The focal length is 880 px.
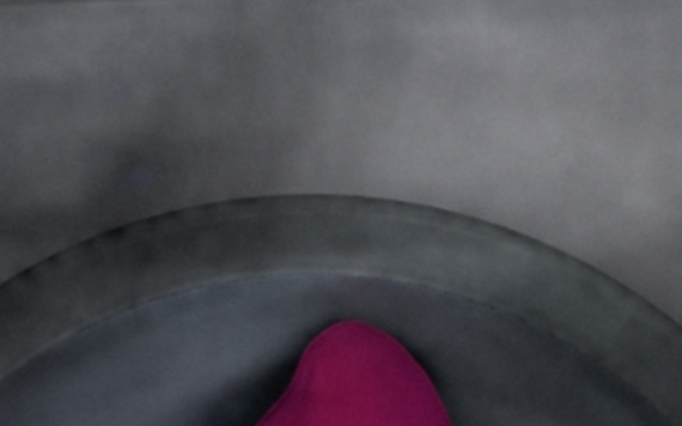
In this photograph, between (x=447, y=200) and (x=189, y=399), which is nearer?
(x=447, y=200)

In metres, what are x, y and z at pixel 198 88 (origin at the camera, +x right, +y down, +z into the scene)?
(-0.020, -0.018, 0.123)

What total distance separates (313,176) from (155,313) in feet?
0.116

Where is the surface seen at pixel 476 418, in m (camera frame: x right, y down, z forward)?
(0.026, 0.039, 0.168)

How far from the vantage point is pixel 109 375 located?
15.1 centimetres

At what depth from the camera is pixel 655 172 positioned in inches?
5.07

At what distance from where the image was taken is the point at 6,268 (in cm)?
12.0

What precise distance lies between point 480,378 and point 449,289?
0.042 meters

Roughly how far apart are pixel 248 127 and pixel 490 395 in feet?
0.237

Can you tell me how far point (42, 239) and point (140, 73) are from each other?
0.027 m

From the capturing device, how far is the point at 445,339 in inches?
6.06

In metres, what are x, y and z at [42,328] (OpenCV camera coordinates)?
(-0.041, 0.016, 0.119)

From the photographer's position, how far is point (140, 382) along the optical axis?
15.8 cm

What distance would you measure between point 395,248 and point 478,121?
2.2 centimetres

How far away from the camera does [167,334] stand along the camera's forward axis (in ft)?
0.488

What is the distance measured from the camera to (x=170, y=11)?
0.123 m

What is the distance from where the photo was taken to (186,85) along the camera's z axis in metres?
0.123

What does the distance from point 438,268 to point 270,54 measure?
38 millimetres

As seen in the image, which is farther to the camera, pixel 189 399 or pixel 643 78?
pixel 189 399

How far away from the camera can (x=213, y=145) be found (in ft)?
0.405
